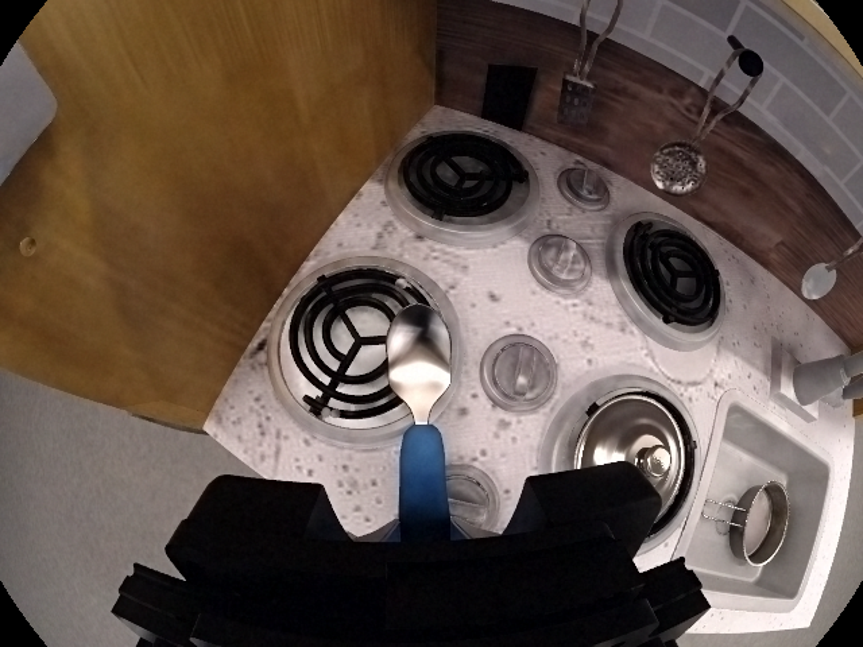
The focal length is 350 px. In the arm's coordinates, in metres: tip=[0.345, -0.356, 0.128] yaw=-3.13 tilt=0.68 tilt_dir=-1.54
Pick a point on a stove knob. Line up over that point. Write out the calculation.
Stove knob: at (519, 378)
Going straight down, the gripper lands at: (423, 508)
Error right in the picture ≈ 0.061 m
Error up in the picture ≈ 0.075 m
Picture right, in the arm's axes = (cos(yaw), sin(yaw)) = (cos(-3.13), sin(-3.13)) = (-1.000, -0.012)
Picture up, in the arm's axes = (-sin(yaw), cos(yaw)) = (0.012, -1.000)
Move = error right · picture right + error up · picture up = 0.061 · (-1.000, -0.012) + 0.075 · (0.012, -1.000) = (-0.060, -0.076) m
New position = tip + move = (0.345, -0.356) + (-0.060, -0.076) = (0.285, -0.432) m
Distance to move = √((-0.060)² + (-0.076)²) = 0.097 m
Lined up to begin with (within 0.02 m)? 0.097 ≥ 0.02, so no
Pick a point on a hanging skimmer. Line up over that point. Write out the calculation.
Hanging skimmer: at (681, 147)
Going straight down, the gripper lands at: (423, 508)
Error right in the picture ≈ 0.204 m
Error up in the picture ≈ 0.220 m
Picture right, in the arm's axes = (cos(yaw), sin(yaw)) = (cos(-3.13), sin(-3.13)) = (-1.000, -0.012)
Picture up, in the arm's axes = (-sin(yaw), cos(yaw)) = (0.012, -1.000)
Move = error right · picture right + error up · picture up = 0.204 · (-1.000, -0.012) + 0.220 · (0.012, -1.000) = (-0.201, -0.222) m
New position = tip + move = (0.345, -0.356) + (-0.201, -0.222) = (0.144, -0.578) m
Distance to move = √((-0.201)² + (-0.222)²) = 0.299 m
Lined up to begin with (within 0.02 m)? 0.299 ≥ 0.02, so no
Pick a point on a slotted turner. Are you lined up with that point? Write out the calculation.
Slotted turner: at (581, 81)
Going straight down, the gripper lands at: (423, 508)
Error right in the picture ≈ 0.129 m
Error up in the picture ≈ 0.273 m
Picture right, in the arm's axes = (cos(yaw), sin(yaw)) = (cos(-3.13), sin(-3.13)) = (-1.000, -0.012)
Picture up, in the arm's axes = (-sin(yaw), cos(yaw)) = (0.012, -1.000)
Move = error right · picture right + error up · picture up = 0.129 · (-1.000, -0.012) + 0.273 · (0.012, -1.000) = (-0.126, -0.275) m
New position = tip + move = (0.345, -0.356) + (-0.126, -0.275) = (0.219, -0.631) m
Distance to move = √((-0.126)² + (-0.275)²) = 0.302 m
Lined up (within 0.02 m)? 0.302 ≥ 0.02, so no
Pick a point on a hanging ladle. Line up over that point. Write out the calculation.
Hanging ladle: at (816, 281)
Going straight down, the gripper lands at: (423, 508)
Error right in the picture ≈ 0.390 m
Error up in the picture ≈ 0.124 m
Picture right, in the arm's axes = (cos(yaw), sin(yaw)) = (cos(-3.13), sin(-3.13)) = (-1.000, -0.012)
Picture up, in the arm's axes = (-sin(yaw), cos(yaw)) = (0.012, -1.000)
Move = error right · picture right + error up · picture up = 0.390 · (-1.000, -0.012) + 0.124 · (0.012, -1.000) = (-0.389, -0.129) m
New position = tip + move = (0.345, -0.356) + (-0.389, -0.129) = (-0.044, -0.485) m
Distance to move = √((-0.389)² + (-0.129)²) = 0.410 m
Lined up to begin with (within 0.02 m)? 0.410 ≥ 0.02, so no
